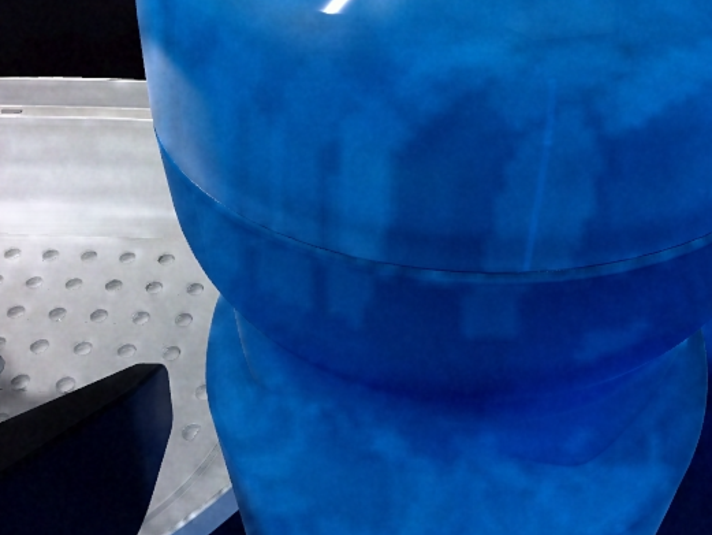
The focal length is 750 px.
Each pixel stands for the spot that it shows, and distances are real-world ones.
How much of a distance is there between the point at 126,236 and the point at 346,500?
0.251 m

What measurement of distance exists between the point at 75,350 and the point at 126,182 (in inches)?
3.36

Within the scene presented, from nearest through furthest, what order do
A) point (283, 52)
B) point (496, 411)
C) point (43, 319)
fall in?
point (283, 52)
point (496, 411)
point (43, 319)

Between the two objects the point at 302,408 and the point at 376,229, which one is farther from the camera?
the point at 302,408

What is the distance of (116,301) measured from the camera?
0.284 m

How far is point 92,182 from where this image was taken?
0.324 m

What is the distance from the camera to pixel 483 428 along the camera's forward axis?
3.09 inches

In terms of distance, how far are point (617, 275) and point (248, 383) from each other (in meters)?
0.057

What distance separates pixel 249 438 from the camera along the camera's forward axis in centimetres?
9.7

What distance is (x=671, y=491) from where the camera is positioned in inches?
3.75

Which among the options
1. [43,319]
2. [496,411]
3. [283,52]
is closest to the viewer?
[283,52]

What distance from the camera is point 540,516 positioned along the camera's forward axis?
86mm

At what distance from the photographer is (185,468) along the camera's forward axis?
22.8 centimetres

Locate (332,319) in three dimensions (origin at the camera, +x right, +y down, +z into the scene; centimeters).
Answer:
(-0.2, 0.5, 6.6)

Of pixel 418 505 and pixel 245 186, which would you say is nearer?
pixel 245 186

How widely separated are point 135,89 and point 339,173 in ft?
0.907

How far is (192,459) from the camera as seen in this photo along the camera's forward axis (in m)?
0.231

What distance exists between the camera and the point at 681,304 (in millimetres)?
65

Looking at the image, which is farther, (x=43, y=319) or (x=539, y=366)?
(x=43, y=319)

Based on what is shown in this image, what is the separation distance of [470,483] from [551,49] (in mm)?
52

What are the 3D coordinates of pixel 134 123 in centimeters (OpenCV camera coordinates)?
(-9.1, -5.9, 31.2)

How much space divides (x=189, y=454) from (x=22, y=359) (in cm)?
7.7

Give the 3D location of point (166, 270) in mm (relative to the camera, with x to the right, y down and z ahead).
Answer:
(-74, 1, 296)
